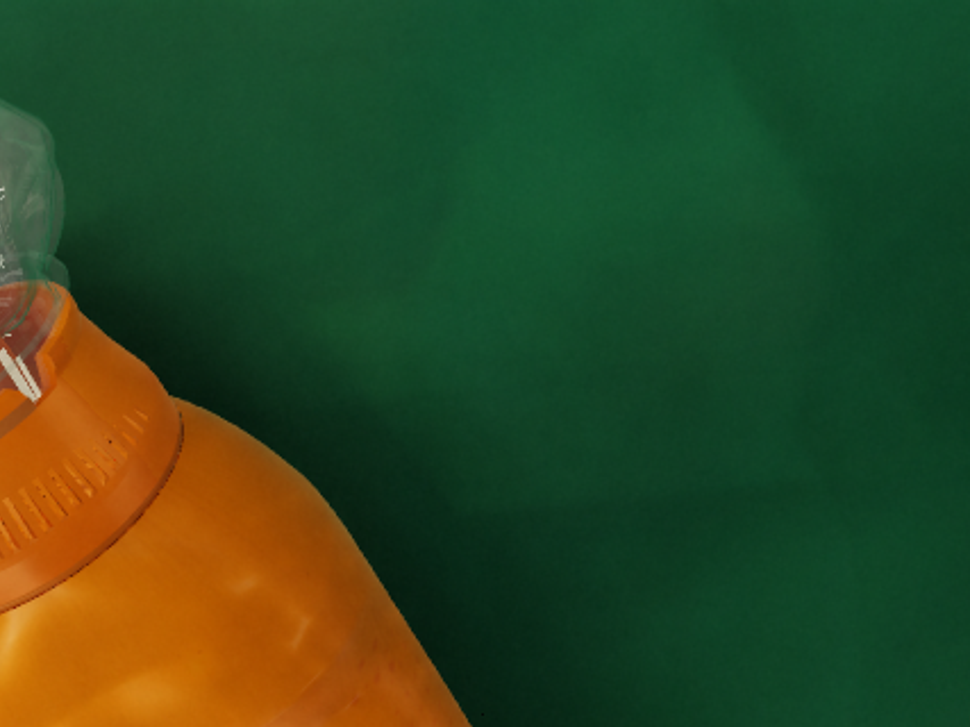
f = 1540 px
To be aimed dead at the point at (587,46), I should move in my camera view up.
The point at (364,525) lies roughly 19.9 centimeters from the fingertips.
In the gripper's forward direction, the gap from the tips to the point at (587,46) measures 19.1 centimeters.
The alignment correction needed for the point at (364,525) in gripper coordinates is 0.8 centimeters to the right and 7.0 centimeters down.
